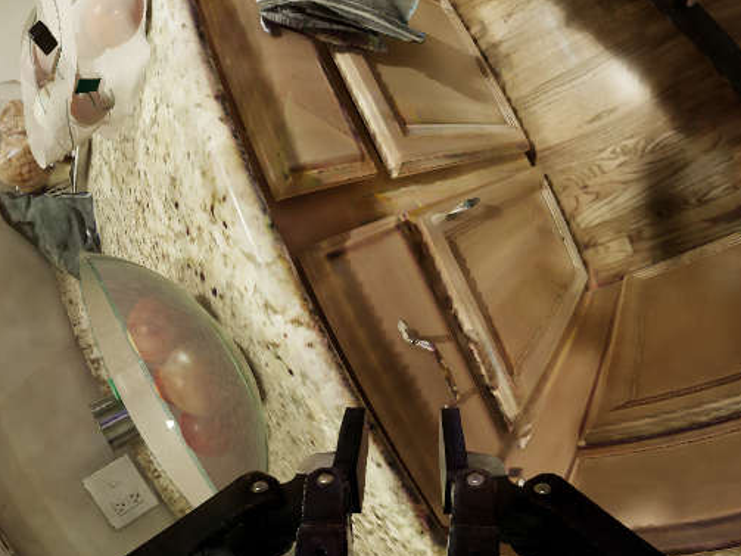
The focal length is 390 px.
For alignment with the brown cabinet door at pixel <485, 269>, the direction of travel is right.
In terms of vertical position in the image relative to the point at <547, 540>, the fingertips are further up.
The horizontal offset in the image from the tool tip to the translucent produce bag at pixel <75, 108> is 31.1 cm to the left.
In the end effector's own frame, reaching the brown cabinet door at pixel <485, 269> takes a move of 11.0 cm to the right, 3.4 cm down and 40.7 cm forward.
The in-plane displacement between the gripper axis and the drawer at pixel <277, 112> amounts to 11.9 cm to the left and 15.7 cm up.
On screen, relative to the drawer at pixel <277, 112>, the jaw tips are lower.
